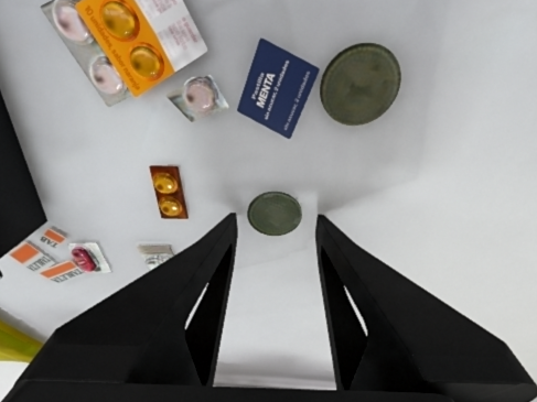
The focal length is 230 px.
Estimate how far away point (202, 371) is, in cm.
7.9
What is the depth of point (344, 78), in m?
0.09
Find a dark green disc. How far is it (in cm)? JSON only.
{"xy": [265, 217], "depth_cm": 12.2}
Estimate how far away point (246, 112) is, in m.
0.10
